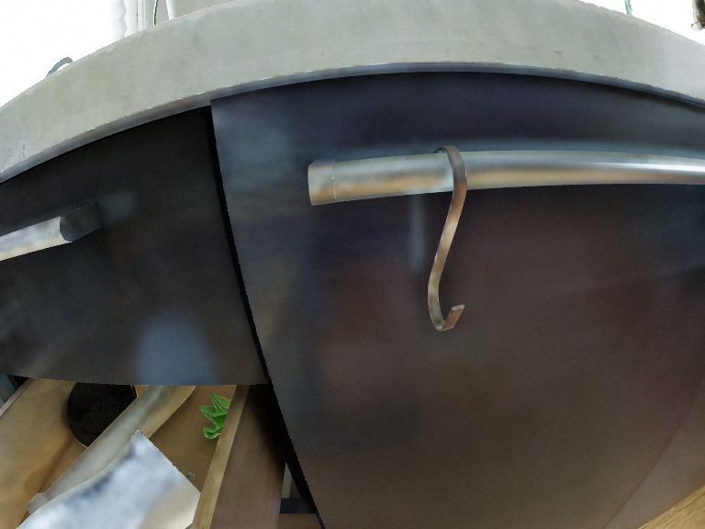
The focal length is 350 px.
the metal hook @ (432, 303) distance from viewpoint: 14.8 centimetres
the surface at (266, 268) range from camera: 15.9 centimetres
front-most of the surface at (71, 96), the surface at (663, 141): the surface at (71, 96)
